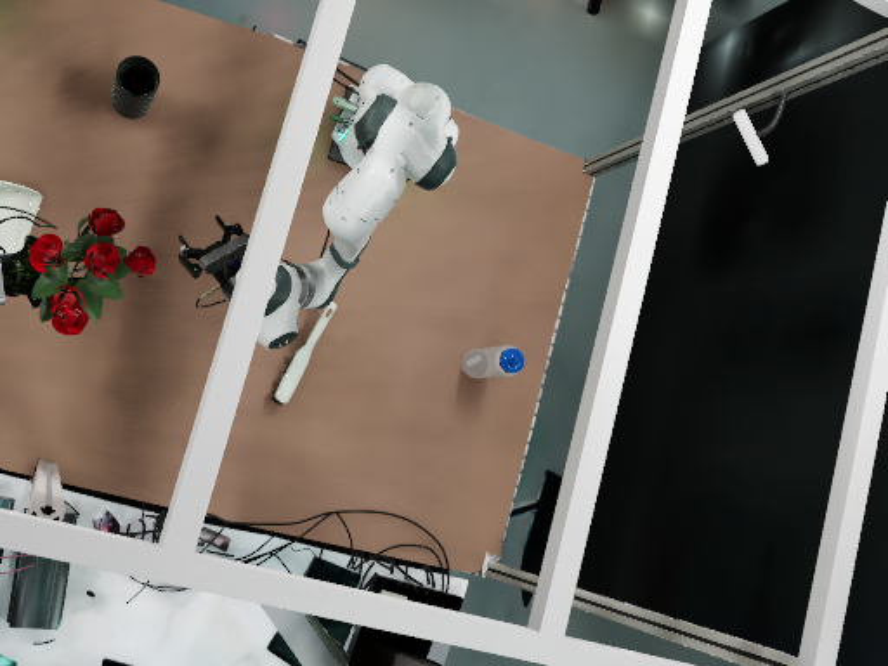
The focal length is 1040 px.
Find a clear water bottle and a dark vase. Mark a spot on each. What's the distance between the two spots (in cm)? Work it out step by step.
Clear water bottle: pixel (479, 358), depth ≈ 264.0 cm
Dark vase: pixel (136, 82), depth ≈ 247.4 cm
Difference across the image ≈ 105.5 cm
Depth difference = 264.0 − 247.4 = 16.6 cm
Total distance = √(difference across the image² + depth difference²) = √(105.5² + 16.6²) = 106.8 cm
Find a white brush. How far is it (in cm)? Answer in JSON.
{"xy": [299, 366], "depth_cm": 253.1}
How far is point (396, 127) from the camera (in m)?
1.991
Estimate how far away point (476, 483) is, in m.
2.743
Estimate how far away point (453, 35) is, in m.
3.601
